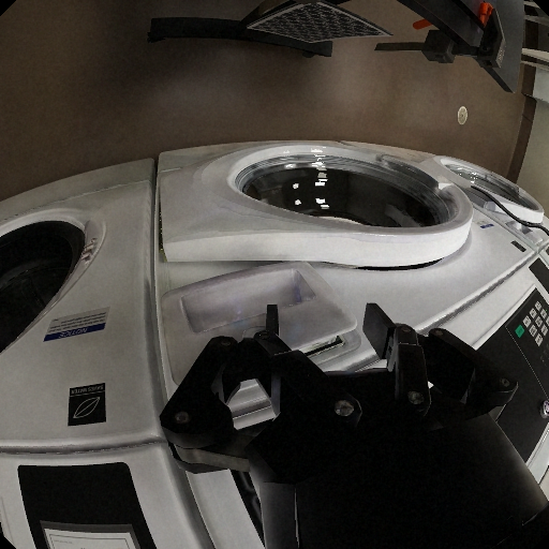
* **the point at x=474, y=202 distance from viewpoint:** 507 mm
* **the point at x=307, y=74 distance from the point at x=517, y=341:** 1022 mm
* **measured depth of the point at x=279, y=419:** 74 mm
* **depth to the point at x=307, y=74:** 772 mm
